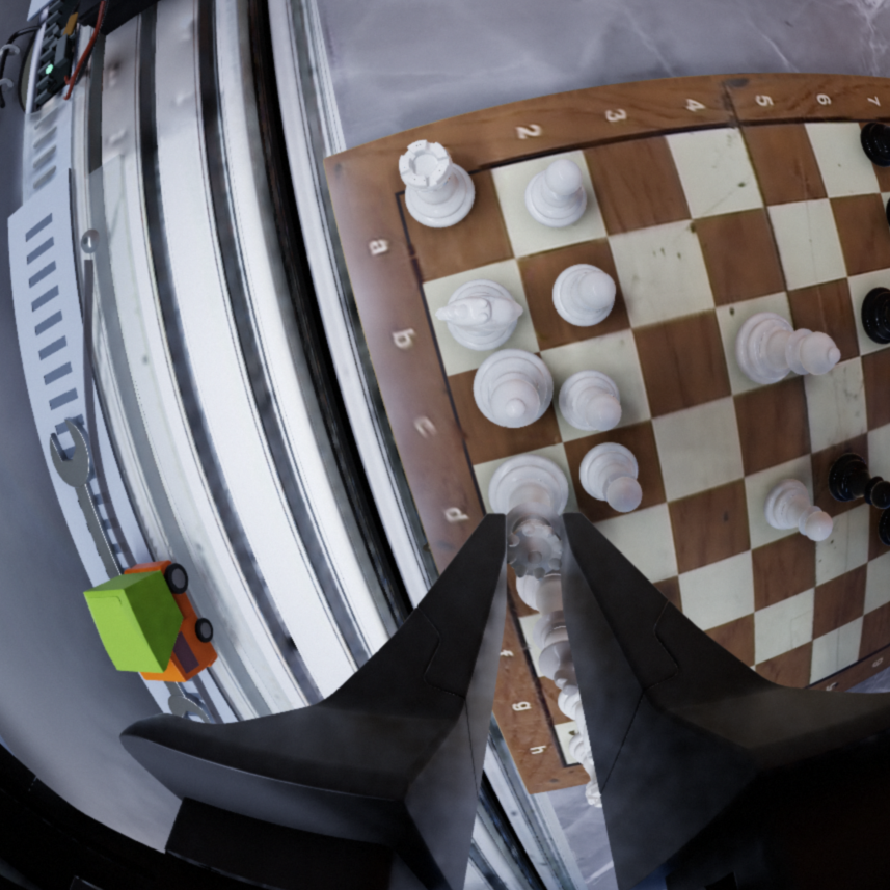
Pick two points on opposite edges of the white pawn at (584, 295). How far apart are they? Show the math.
True size ≈ 1.6 cm
Endpoints: (584, 264), (584, 326)
Size in the image = 326 − 264 = 62 px
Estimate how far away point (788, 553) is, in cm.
13.8
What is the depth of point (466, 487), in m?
0.13
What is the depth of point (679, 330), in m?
0.13
